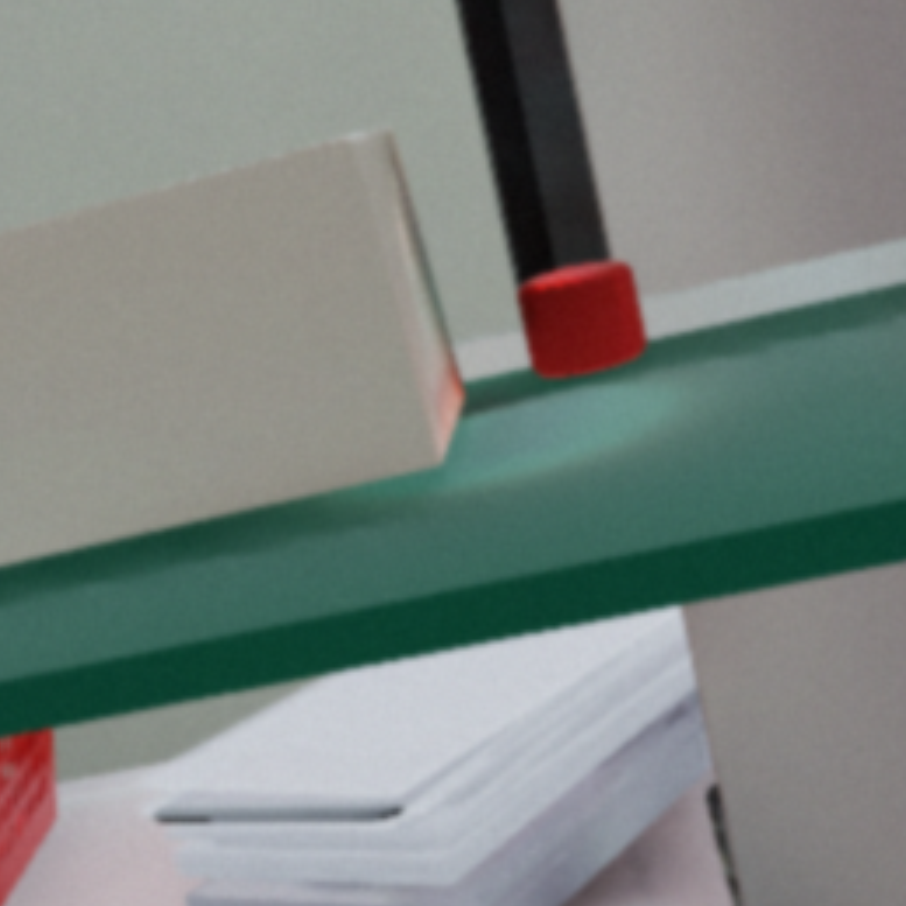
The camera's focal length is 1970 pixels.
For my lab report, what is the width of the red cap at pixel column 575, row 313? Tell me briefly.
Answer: It's about 17 millimetres across.
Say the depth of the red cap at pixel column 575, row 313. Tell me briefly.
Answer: The red cap at pixel column 575, row 313 sits about 294 millimetres away.
